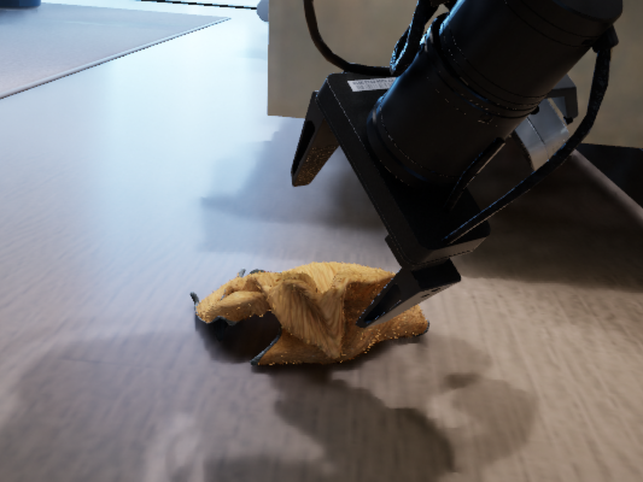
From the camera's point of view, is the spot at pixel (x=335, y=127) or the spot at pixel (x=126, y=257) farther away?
the spot at pixel (x=126, y=257)
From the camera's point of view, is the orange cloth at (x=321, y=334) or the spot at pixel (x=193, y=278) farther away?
the spot at pixel (x=193, y=278)
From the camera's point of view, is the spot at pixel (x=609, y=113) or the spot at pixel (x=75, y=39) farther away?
the spot at pixel (x=75, y=39)
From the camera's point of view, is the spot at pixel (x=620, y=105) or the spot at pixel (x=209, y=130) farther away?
the spot at pixel (x=209, y=130)
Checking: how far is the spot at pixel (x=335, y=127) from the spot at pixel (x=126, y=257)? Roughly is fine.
approximately 28 cm
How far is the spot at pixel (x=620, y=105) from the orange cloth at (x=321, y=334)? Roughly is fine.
approximately 35 cm
